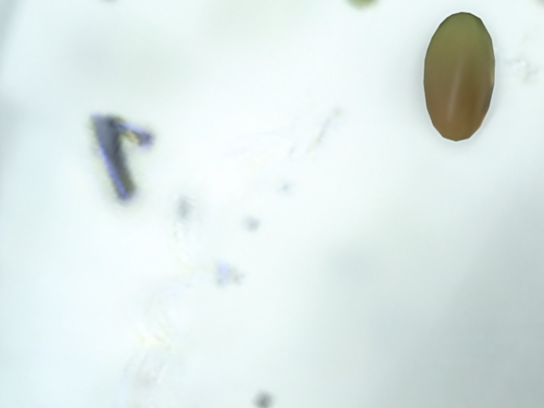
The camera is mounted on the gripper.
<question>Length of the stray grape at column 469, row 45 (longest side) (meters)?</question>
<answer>Maybe 0.027 m.</answer>
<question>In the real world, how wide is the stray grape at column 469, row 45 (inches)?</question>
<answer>Around 0.6 in across.</answer>
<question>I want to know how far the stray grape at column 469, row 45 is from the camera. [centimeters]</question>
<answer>Roughly 12.8 cm from the viewpoint.</answer>
